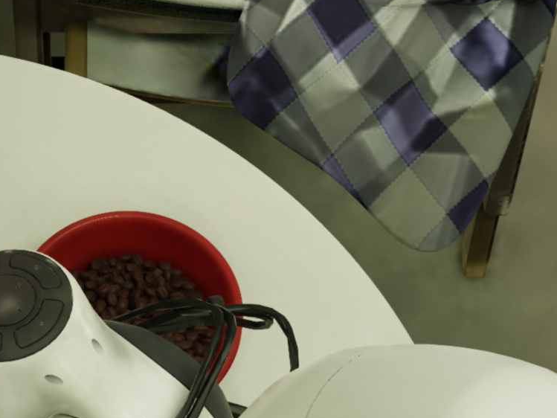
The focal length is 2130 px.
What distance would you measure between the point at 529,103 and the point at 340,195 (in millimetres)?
391

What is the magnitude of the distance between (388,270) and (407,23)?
0.57 meters

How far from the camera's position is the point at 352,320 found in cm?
161.3

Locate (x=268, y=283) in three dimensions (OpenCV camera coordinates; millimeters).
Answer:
(-8, 57, 1623)

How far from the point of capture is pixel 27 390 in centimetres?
110.4

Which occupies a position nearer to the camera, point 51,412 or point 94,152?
point 51,412

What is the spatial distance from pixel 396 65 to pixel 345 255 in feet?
1.12

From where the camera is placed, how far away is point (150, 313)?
1.56m

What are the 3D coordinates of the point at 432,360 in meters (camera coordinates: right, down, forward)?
(0.063, 0.062, 0.873)

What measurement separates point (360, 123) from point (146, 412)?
0.83m

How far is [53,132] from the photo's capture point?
1675 millimetres

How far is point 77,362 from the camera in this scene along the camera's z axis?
1.10m

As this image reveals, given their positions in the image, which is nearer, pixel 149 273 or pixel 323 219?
pixel 149 273

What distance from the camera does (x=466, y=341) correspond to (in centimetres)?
244.2

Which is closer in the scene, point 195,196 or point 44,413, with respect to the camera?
point 44,413

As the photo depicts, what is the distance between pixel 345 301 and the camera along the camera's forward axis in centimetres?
162.0

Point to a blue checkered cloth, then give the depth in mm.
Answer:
(434, 132), 1913 mm

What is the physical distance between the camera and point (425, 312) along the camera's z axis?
245.7cm
